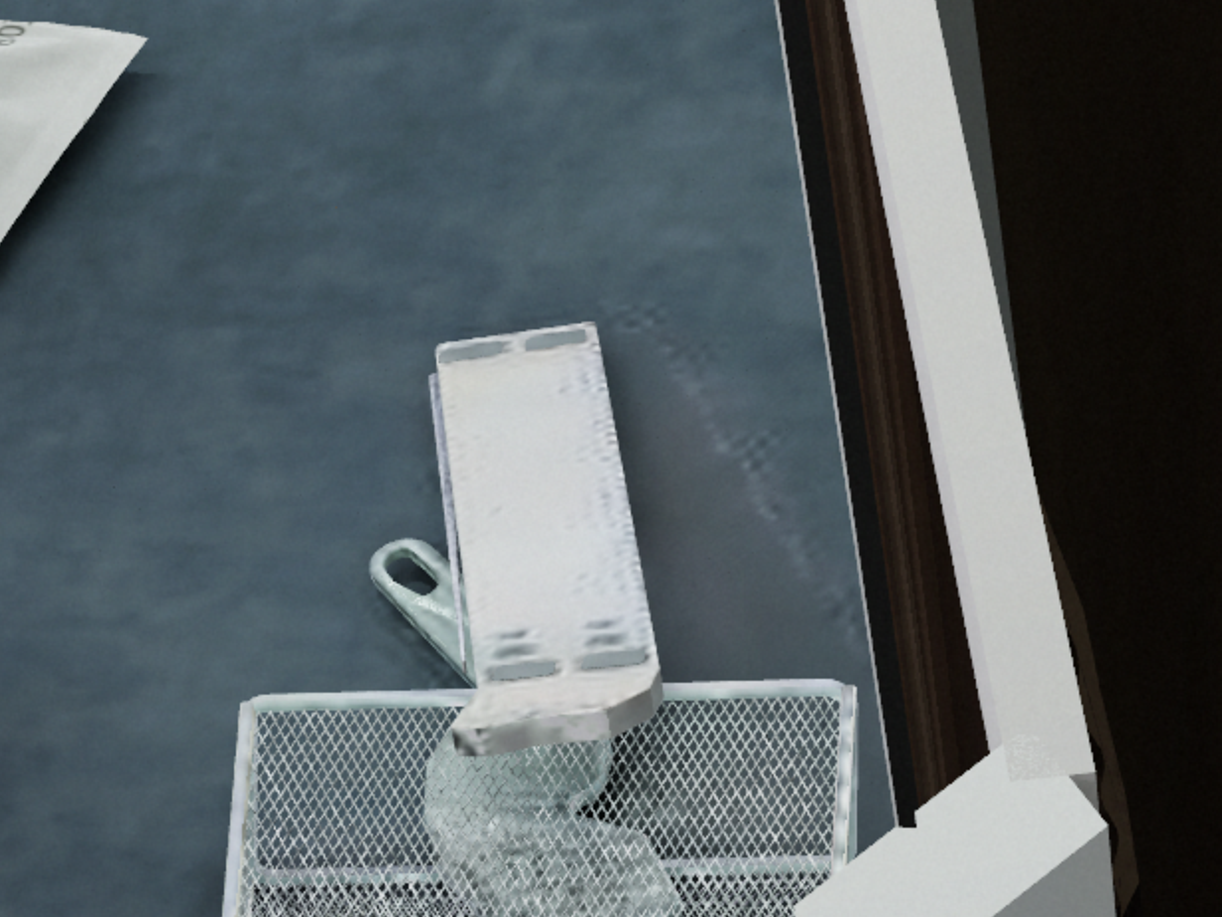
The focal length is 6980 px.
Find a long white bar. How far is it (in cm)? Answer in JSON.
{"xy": [564, 650], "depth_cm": 209.2}
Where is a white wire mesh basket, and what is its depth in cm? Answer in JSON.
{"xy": [244, 856], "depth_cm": 214.2}
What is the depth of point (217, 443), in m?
2.302
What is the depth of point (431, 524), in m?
2.260
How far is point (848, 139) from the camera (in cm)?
120.4
